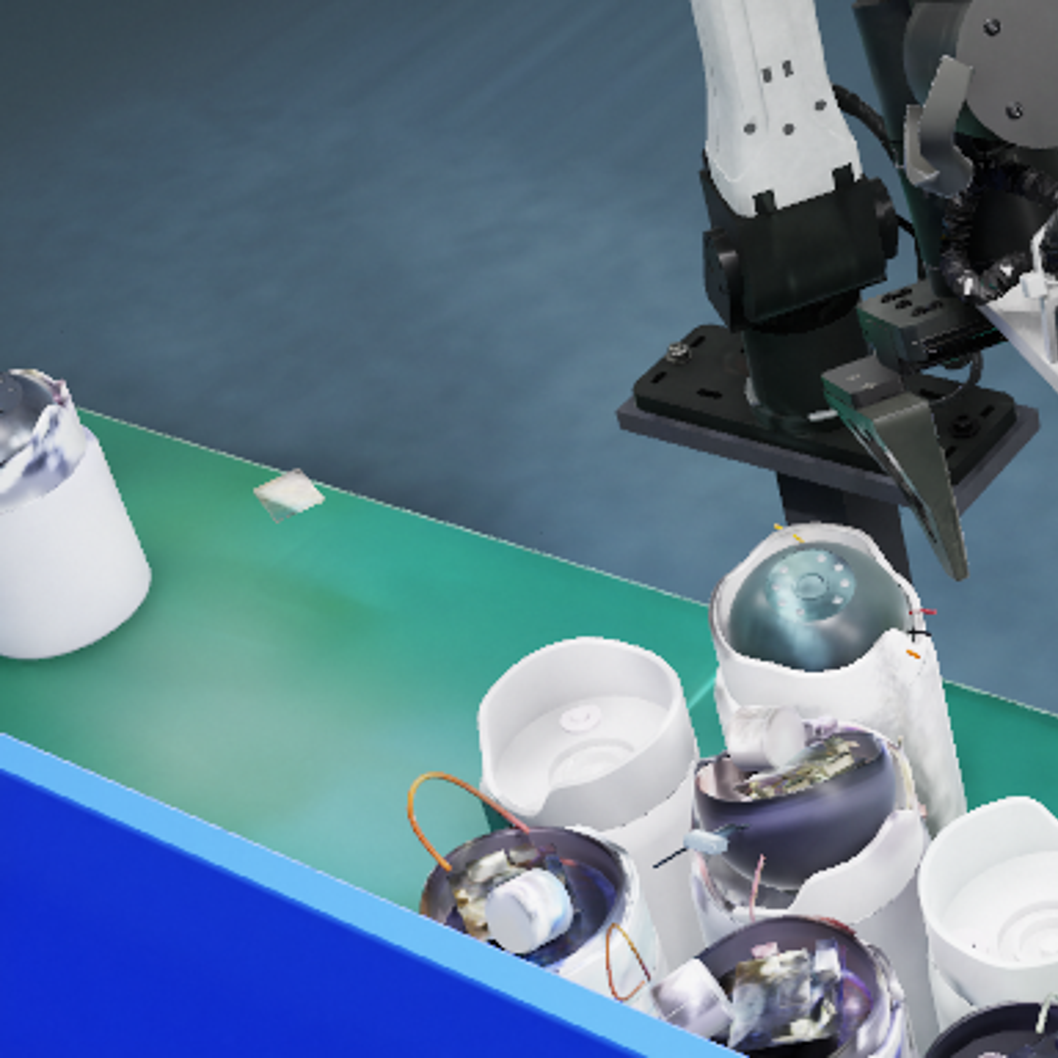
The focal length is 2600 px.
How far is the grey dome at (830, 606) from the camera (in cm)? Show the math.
Real span: about 7.1 cm
Endpoints: (730, 606), (908, 606)
Span in the image = 908 - 730 = 178 px
Distance = focal length * real span / span in the image = 2600 * 7.1 / 178 = 103.7 cm
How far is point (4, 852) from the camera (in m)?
0.613
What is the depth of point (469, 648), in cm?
125.1
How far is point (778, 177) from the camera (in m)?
1.190
